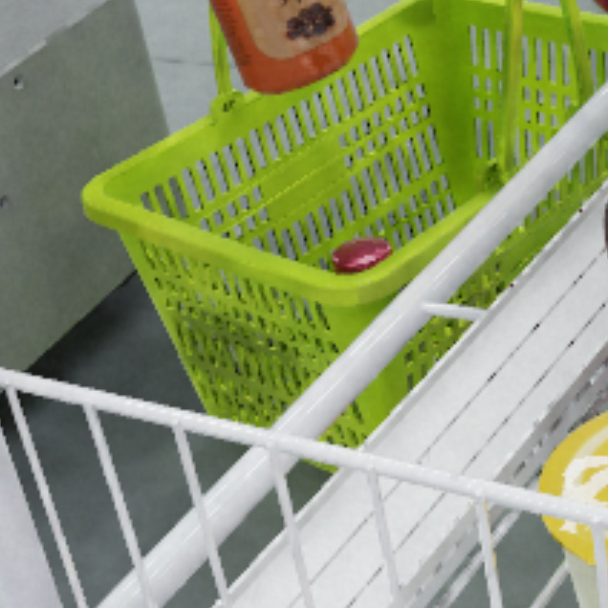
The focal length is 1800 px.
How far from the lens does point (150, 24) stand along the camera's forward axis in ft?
6.15

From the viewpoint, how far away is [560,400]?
0.49m

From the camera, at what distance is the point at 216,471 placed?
3.838 ft

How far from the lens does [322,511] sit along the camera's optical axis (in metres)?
0.47

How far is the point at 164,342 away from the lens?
52.10 inches

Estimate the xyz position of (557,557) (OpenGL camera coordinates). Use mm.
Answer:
(147, -147, -1027)

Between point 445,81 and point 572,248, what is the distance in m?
0.77

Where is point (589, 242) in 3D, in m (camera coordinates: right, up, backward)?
(0.090, 0.019, -0.563)

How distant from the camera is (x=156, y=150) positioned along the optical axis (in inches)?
45.94

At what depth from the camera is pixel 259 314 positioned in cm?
107.3

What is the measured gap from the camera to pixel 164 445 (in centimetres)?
120.7
